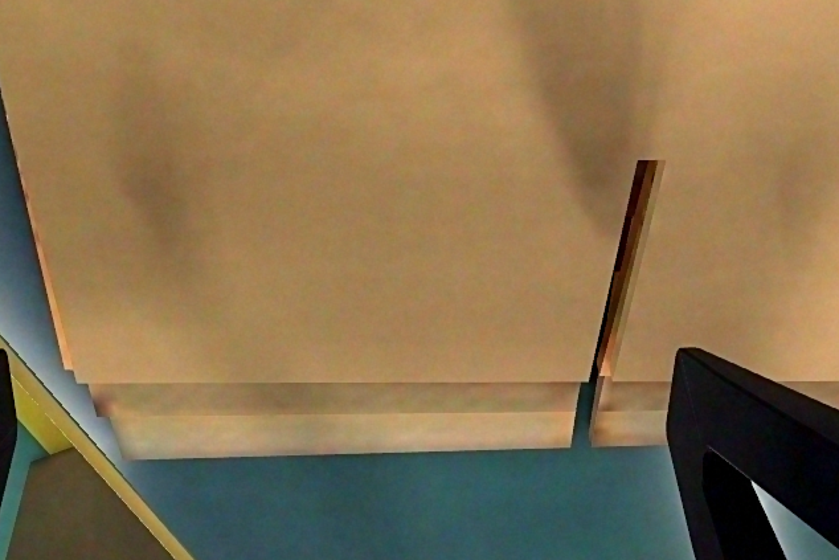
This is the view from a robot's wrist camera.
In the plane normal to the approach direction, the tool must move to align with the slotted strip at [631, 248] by 0.04 m right and 0.01 m up.
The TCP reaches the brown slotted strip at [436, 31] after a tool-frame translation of 0.01 m right, 0.05 m up and 0.01 m forward.
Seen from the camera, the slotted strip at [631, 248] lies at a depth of 0.17 m.
